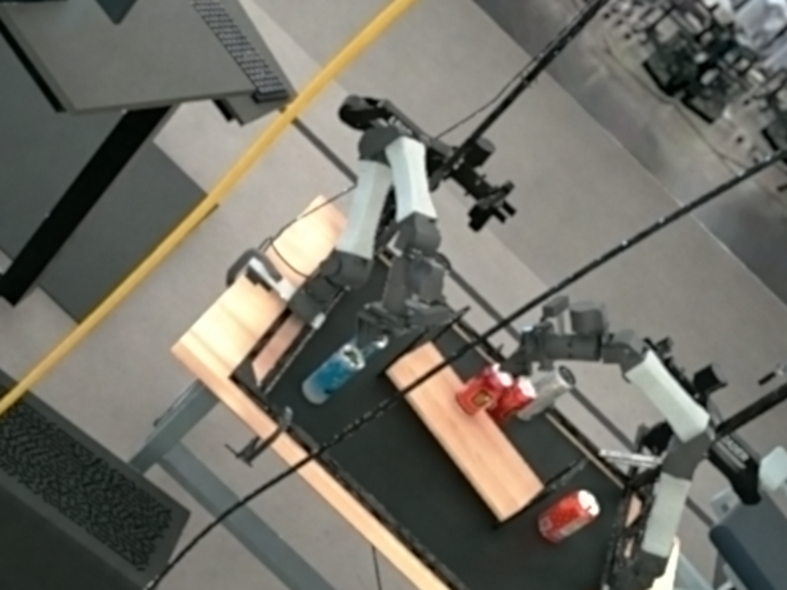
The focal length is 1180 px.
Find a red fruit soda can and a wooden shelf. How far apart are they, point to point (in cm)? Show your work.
Red fruit soda can: at (585, 506), depth ≈ 249.5 cm
Wooden shelf: at (504, 465), depth ≈ 254.8 cm
Difference in the image plane ≈ 18.0 cm
Depth difference = 254.8 - 249.5 = 5.3 cm
Straight-line distance = √(difference in the image plane² + depth difference²) = √(18.0² + 5.3²) = 18.8 cm
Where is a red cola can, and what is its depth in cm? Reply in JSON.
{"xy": [487, 388], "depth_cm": 251.6}
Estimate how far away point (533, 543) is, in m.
2.51
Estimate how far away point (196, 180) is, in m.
4.08
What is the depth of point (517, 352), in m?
2.44
